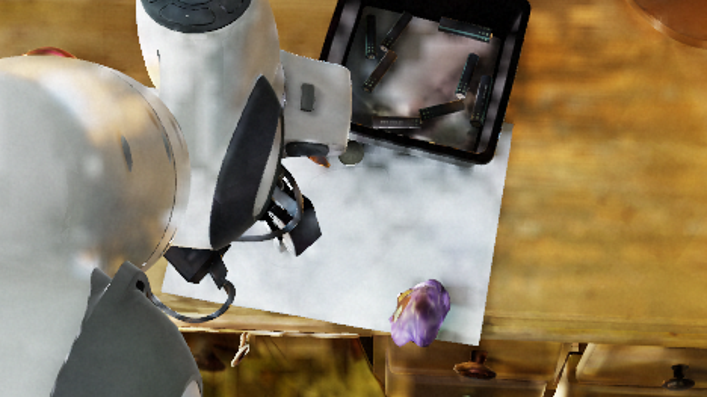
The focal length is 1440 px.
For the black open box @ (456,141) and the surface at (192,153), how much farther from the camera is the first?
It's 1.5 feet farther away.
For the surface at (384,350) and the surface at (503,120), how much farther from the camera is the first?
It's 0.7 feet farther away.
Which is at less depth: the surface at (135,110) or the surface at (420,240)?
It's the surface at (135,110).
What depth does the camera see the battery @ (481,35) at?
Roughly 4.4 feet.
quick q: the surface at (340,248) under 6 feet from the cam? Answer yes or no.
yes
